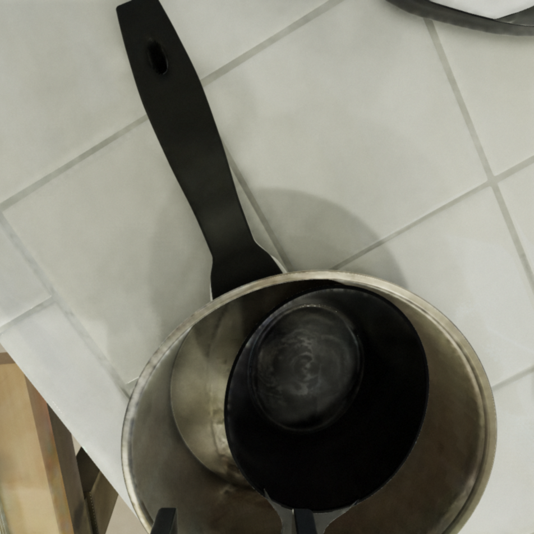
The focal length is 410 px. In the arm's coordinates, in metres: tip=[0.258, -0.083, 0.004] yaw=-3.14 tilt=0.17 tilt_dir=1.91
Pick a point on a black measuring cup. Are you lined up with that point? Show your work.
Black measuring cup: at (314, 420)
Where the gripper would land: (231, 409)
Offset right in the image ≈ 0.045 m
Offset up in the image ≈ -0.001 m
Image right, in the arm's axes = (cos(yaw), sin(yaw)) = (cos(-3.14), sin(-3.14)) = (-1.000, -0.002)
Image up, in the arm's axes = (-sin(yaw), cos(yaw)) = (0.002, -1.000)
Move = offset right · image right + offset up · image up = 0.045 · (-1.000, -0.002) + (-0.001) · (0.002, -1.000) = (-0.045, 0.001) m
Target = tip + move = (0.258, -0.083) + (-0.045, 0.001) = (0.213, -0.082) m
Length of the move = √((-0.045)² + 0.001²) = 0.045 m
Lined up (within 0.02 m)? 0.045 ≥ 0.02, so no
